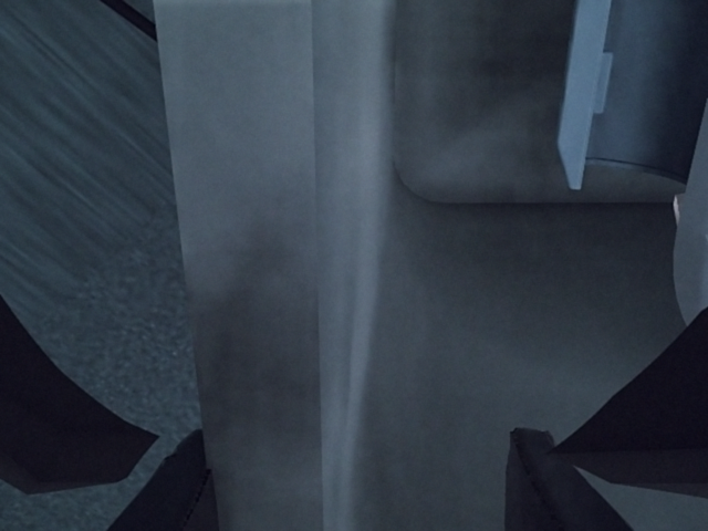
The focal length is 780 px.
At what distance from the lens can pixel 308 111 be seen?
7.2cm

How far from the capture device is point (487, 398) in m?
0.189

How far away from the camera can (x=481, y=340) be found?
0.207 meters

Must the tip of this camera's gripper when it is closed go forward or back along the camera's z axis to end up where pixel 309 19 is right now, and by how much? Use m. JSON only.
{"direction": "back", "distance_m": 0.040}

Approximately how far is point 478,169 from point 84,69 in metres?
0.508

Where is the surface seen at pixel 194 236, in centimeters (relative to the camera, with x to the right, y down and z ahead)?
(-1.6, -0.3, 8.0)

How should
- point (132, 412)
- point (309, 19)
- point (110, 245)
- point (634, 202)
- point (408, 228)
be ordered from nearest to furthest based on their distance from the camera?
point (309, 19)
point (408, 228)
point (634, 202)
point (110, 245)
point (132, 412)

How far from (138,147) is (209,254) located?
657 millimetres

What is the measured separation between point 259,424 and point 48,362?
0.076 m

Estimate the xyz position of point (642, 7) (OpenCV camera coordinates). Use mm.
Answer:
(52, -47, 143)

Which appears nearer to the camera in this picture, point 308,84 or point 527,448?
point 308,84

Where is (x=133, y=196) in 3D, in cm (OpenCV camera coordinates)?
(-20.4, -6.4, 72.7)

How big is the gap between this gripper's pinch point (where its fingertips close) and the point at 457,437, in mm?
74

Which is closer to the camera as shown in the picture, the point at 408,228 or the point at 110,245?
the point at 408,228

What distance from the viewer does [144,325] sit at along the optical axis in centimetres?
79.6

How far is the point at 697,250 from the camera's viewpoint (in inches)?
5.06

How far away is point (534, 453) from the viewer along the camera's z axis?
0.097m

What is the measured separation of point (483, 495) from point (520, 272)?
0.277 ft

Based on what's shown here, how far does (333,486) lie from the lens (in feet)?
0.353

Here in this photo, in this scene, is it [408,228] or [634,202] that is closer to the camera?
[408,228]

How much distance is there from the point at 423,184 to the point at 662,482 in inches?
9.81

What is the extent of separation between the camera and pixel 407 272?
22.3 cm

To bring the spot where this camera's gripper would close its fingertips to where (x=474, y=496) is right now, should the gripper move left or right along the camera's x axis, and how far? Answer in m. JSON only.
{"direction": "right", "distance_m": 0.024}

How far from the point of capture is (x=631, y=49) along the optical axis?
14.7 centimetres

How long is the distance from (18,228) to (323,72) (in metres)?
0.730

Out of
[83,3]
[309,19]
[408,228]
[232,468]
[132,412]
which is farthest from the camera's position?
[132,412]

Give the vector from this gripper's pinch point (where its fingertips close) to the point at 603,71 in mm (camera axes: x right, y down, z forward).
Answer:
(42, -61, 29)
